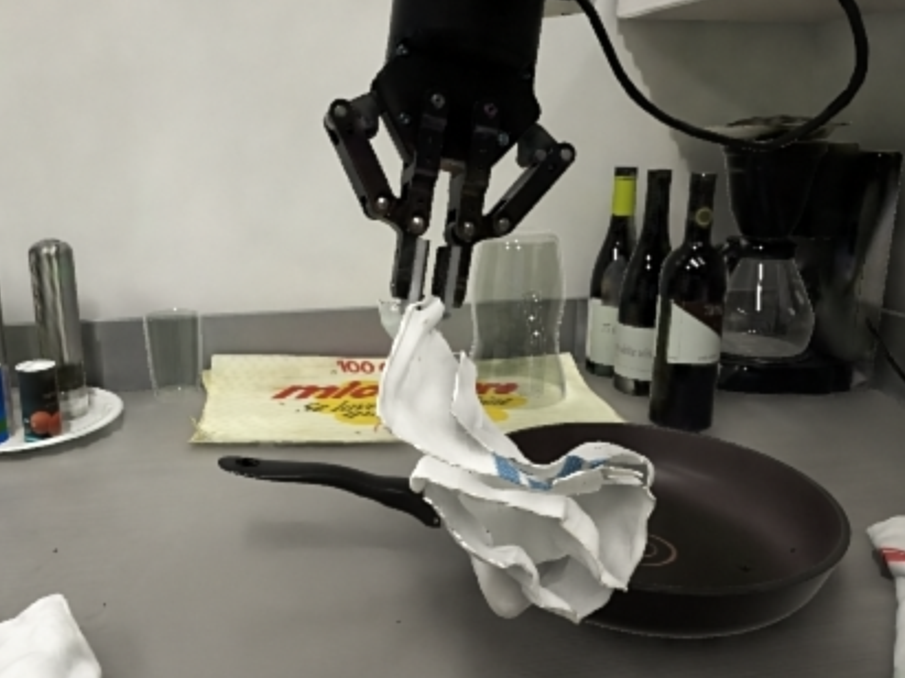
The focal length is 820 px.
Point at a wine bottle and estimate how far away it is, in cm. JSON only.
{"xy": [690, 399], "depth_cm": 95.2}
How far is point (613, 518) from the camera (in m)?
0.396
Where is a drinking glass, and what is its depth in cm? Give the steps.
Position in the image: (175, 362)
Edges: (171, 308), (171, 402)
Apparent span = 402 - 308 = 94 px
True span ~ 12.9 cm
Depth = focal length * true span / apparent span = 820 * 12.9 / 94 = 112.5 cm
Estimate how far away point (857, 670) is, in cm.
54.8
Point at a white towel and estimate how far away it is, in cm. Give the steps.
Position in the image: (569, 516)
Edges: (378, 388), (629, 580)
Apparent span = sqrt((629 - 378)**2 + (580 - 388)**2) = 316 px
True span ~ 15.1 cm
Depth = focal length * true span / apparent span = 820 * 15.1 / 316 = 39.2 cm
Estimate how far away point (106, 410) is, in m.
1.002
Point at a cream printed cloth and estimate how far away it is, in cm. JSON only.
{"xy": [349, 403], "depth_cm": 104.5}
